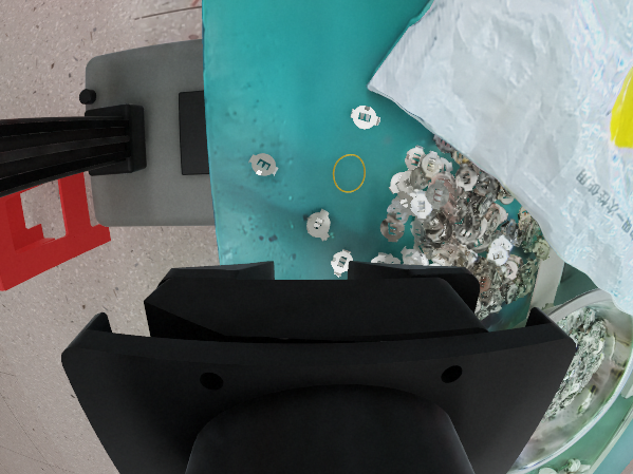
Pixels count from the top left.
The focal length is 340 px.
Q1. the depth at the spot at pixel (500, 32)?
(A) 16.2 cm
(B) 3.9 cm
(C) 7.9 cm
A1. A

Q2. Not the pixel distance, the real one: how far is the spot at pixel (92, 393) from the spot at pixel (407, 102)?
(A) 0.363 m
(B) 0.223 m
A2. B

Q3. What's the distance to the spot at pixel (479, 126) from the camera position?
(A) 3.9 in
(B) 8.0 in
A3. B

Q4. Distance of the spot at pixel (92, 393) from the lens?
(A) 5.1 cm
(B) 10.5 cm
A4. A

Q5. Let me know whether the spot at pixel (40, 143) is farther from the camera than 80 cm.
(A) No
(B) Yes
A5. A

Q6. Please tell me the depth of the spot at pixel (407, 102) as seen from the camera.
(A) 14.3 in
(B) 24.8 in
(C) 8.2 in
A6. C

